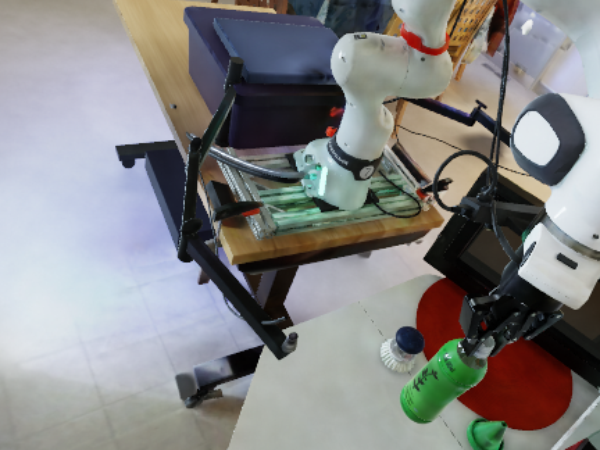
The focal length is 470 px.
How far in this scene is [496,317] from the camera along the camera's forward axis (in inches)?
22.00

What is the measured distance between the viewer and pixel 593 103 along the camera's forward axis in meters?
0.455

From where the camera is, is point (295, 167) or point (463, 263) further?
point (295, 167)

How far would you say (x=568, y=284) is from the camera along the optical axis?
435mm

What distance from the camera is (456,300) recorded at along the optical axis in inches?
42.46

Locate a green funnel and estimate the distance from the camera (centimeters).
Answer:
(478, 435), 83.8 centimeters

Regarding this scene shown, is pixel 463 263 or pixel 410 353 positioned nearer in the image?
pixel 410 353

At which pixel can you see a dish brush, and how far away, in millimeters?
[410, 345], 866 millimeters

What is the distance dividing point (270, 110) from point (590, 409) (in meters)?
0.948

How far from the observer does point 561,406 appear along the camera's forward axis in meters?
0.947

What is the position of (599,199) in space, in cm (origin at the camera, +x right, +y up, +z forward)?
(28.0, 2.4, 42.7)

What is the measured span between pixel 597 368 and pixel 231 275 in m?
0.810

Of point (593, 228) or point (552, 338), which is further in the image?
point (552, 338)

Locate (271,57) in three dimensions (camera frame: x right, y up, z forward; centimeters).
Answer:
(-6.9, 41.3, 116.6)

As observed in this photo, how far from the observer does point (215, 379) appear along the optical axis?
144.6cm

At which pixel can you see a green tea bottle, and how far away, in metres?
[438, 395], 0.661 metres

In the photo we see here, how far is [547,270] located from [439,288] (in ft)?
2.182

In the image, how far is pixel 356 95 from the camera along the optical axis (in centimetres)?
90.4

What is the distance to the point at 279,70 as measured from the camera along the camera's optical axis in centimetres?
113.5

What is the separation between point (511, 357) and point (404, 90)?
24.19 inches
